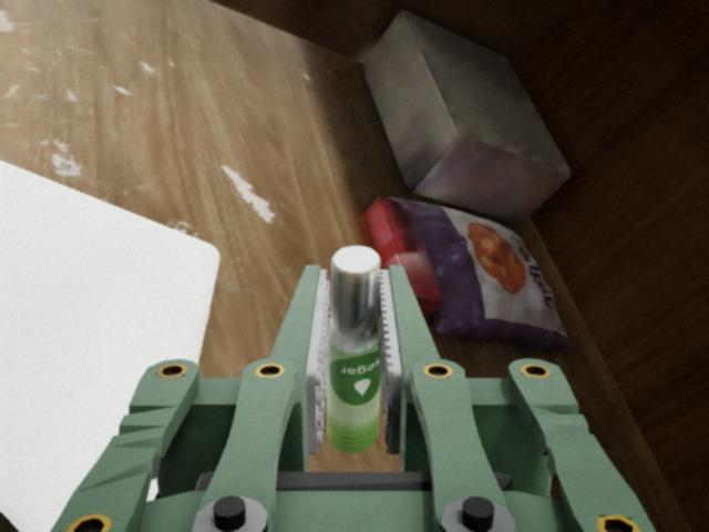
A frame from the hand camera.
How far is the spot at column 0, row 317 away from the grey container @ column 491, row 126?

16.8 inches.

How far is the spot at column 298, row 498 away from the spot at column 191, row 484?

1.7 inches.

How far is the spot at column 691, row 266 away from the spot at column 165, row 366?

20.0 inches.

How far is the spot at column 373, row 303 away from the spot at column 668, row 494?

16.6 inches.

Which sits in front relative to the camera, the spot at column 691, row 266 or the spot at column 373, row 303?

The spot at column 373, row 303.

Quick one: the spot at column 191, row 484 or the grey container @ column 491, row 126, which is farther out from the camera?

The grey container @ column 491, row 126.

